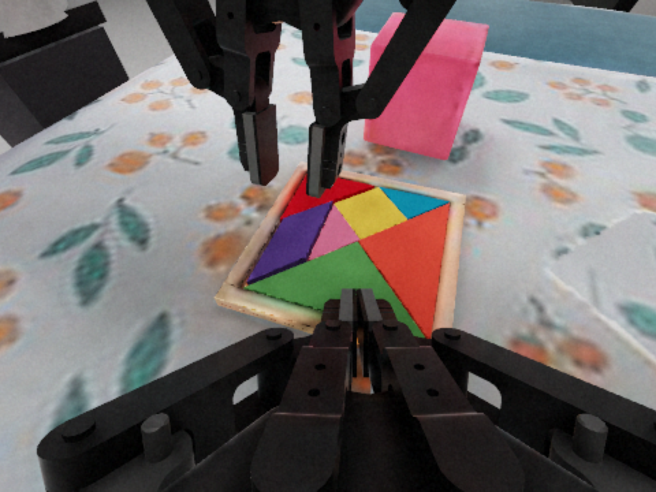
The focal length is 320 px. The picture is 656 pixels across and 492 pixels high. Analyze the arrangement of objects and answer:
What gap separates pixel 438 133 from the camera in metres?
0.227

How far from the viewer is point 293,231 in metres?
0.191

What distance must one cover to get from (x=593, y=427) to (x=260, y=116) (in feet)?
0.515

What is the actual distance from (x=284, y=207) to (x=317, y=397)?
0.153m

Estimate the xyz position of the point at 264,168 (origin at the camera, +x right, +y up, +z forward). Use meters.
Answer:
(-0.033, 0.040, 0.167)

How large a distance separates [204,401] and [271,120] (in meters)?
0.132

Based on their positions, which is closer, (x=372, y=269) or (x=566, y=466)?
(x=566, y=466)

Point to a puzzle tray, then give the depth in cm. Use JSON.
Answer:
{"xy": [241, 295], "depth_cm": 16.5}

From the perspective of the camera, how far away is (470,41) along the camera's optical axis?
20.4cm

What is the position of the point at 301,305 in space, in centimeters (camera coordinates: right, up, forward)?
(-1.3, -3.0, 16.2)

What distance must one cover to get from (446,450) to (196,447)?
58 millimetres

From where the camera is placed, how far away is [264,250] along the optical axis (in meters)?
0.183

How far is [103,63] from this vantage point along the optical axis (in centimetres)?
45.1

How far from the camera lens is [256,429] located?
0.208 feet

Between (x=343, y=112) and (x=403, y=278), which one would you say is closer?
(x=343, y=112)

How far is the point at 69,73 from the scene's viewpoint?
42.0 cm

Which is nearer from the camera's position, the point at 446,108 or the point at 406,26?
the point at 406,26

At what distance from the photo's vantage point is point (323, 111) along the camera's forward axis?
0.440ft
